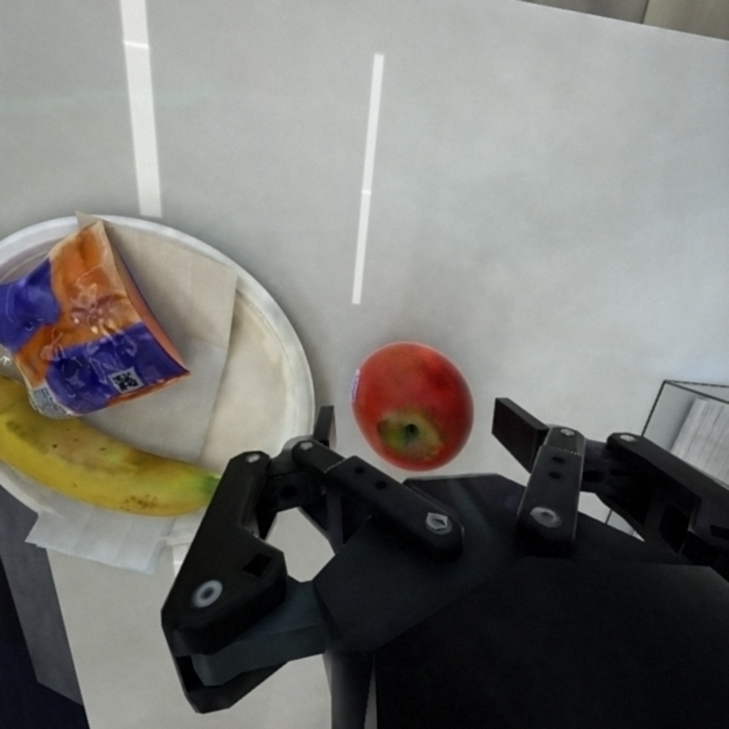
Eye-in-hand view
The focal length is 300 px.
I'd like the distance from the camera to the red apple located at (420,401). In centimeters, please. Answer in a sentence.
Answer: Along the camera's viewing axis, the red apple located at (420,401) is 14.6 centimeters out.
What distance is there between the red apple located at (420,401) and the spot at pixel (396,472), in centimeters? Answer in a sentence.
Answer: The real-world distance between the red apple located at (420,401) and the spot at pixel (396,472) is approximately 11.8 centimeters.
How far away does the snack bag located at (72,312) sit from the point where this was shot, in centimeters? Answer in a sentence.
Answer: The camera depth at the snack bag located at (72,312) is 15.3 centimeters.
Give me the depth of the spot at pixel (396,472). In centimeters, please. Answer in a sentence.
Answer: The spot at pixel (396,472) has a depth from the camera of 24.2 centimeters.
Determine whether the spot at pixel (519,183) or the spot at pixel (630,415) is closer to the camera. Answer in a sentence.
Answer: Of the spot at pixel (519,183) and the spot at pixel (630,415), nearest the camera position is the spot at pixel (519,183).
